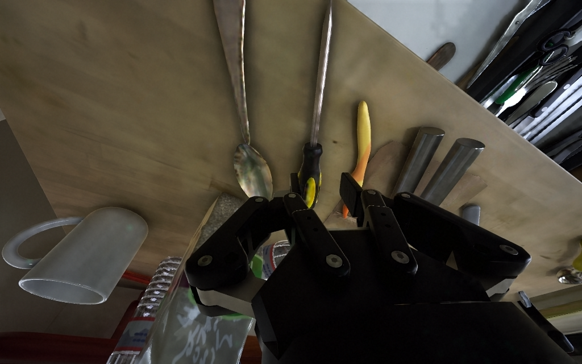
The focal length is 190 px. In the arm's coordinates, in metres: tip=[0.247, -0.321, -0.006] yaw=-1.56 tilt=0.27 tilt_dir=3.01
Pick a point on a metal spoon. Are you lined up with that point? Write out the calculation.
Metal spoon: at (228, 14)
Going straight down, the gripper lands at: (314, 159)
Offset right in the picture ≈ -0.069 m
Offset up in the picture ≈ 0.111 m
Picture right, in the arm's axes = (cos(yaw), sin(yaw)) = (cos(-1.56), sin(-1.56)) = (0.011, -1.000)
Picture up, in the arm's axes = (-sin(yaw), cos(yaw)) = (1.000, 0.011)
Move = offset right × picture right + offset up × picture up = -0.069 × (0.011, -1.000) + 0.111 × (1.000, 0.011) = (0.110, 0.070) m
New position = tip + move = (0.247, -0.321) + (0.110, 0.070) = (0.357, -0.251) m
Length of the move = √(0.110² + 0.070²) = 0.130 m
Lined up (within 0.02 m)? 0.130 ≥ 0.02, so no
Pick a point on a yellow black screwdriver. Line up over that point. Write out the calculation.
Yellow black screwdriver: at (311, 185)
Going straight down, the gripper lands at: (314, 159)
Offset right in the picture ≈ -0.001 m
Offset up in the picture ≈ -0.029 m
Picture right, in the arm's axes = (cos(yaw), sin(yaw)) = (cos(-1.56), sin(-1.56)) = (0.011, -1.000)
Picture up, in the arm's axes = (-sin(yaw), cos(yaw)) = (1.000, 0.011)
Move = offset right × picture right + offset up × picture up = -0.001 × (0.011, -1.000) + (-0.029) × (1.000, 0.011) = (-0.029, 0.001) m
New position = tip + move = (0.247, -0.321) + (-0.029, 0.001) = (0.218, -0.320) m
Length of the move = √((-0.029)² + 0.001²) = 0.029 m
Lined up already (within 0.02 m)? 0.029 ≥ 0.02, so no
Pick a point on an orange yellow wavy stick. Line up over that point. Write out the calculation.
Orange yellow wavy stick: at (363, 157)
Going straight down, the gripper lands at: (314, 159)
Offset right in the picture ≈ 0.054 m
Offset up in the picture ≈ -0.005 m
Picture right, in the arm's axes = (cos(yaw), sin(yaw)) = (cos(-1.56), sin(-1.56)) = (0.011, -1.000)
Picture up, in the arm's axes = (-sin(yaw), cos(yaw)) = (1.000, 0.011)
Move = offset right × picture right + offset up × picture up = 0.054 × (0.011, -1.000) + (-0.005) × (1.000, 0.011) = (-0.004, -0.054) m
New position = tip + move = (0.247, -0.321) + (-0.004, -0.054) = (0.243, -0.375) m
Length of the move = √((-0.004)² + (-0.054)²) = 0.054 m
Lined up already (within 0.02 m)? 0.054 ≥ 0.02, so no
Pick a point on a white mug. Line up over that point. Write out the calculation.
White mug: at (115, 231)
Going straight down, the gripper lands at: (314, 159)
Offset right in the picture ≈ -0.245 m
Offset up in the picture ≈ -0.098 m
Picture right, in the arm's axes = (cos(yaw), sin(yaw)) = (cos(-1.56), sin(-1.56)) = (0.011, -1.000)
Picture up, in the arm's axes = (-sin(yaw), cos(yaw)) = (1.000, 0.011)
Move = offset right × picture right + offset up × picture up = -0.245 × (0.011, -1.000) + (-0.098) × (1.000, 0.011) = (-0.101, 0.244) m
New position = tip + move = (0.247, -0.321) + (-0.101, 0.244) = (0.146, -0.077) m
Length of the move = √((-0.101)² + 0.244²) = 0.264 m
Lined up already (within 0.02 m)? 0.264 ≥ 0.02, so no
